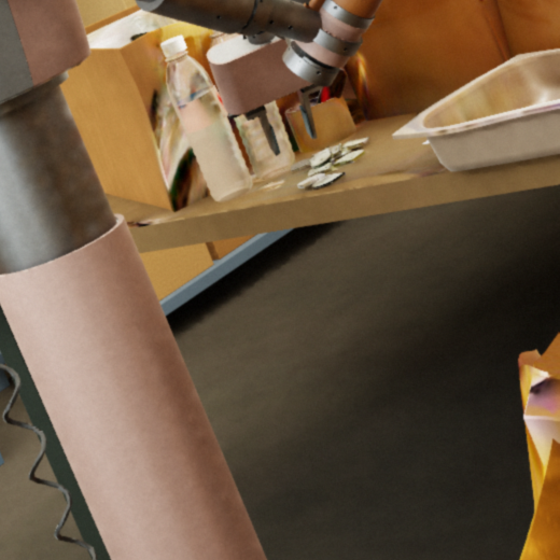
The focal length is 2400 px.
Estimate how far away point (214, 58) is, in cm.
300.5
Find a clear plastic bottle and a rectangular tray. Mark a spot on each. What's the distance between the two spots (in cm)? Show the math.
Clear plastic bottle: pixel (223, 158), depth ≈ 321.3 cm
Rectangular tray: pixel (506, 105), depth ≈ 298.4 cm
Gap in the image plane ≈ 34.9 cm
Depth gap = 321.3 - 298.4 = 22.9 cm
Total distance = √(gap in the image plane² + depth gap²) = √(34.9² + 22.9²) = 41.7 cm
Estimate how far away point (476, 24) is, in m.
3.15
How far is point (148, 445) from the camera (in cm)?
283.2
